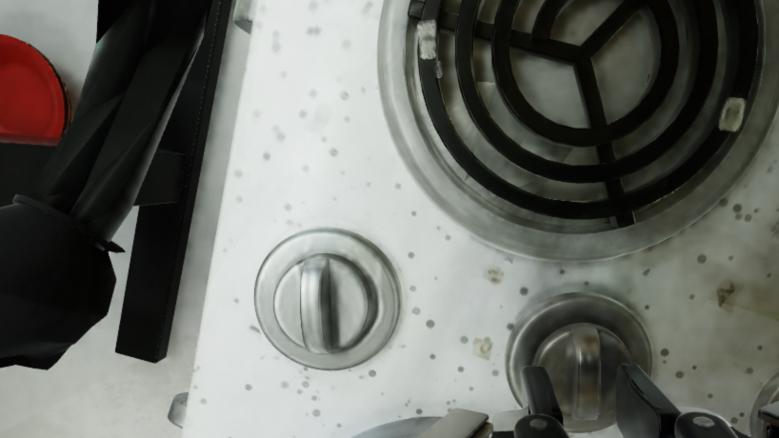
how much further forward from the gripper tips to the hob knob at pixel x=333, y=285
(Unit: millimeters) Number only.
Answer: 10
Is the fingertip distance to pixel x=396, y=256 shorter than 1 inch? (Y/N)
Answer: N
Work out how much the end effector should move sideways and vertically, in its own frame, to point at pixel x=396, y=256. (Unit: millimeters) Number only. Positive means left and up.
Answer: (63, 41)
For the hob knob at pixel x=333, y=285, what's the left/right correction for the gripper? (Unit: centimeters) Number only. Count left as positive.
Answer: 8.4
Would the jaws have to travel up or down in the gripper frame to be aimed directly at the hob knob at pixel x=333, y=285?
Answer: up
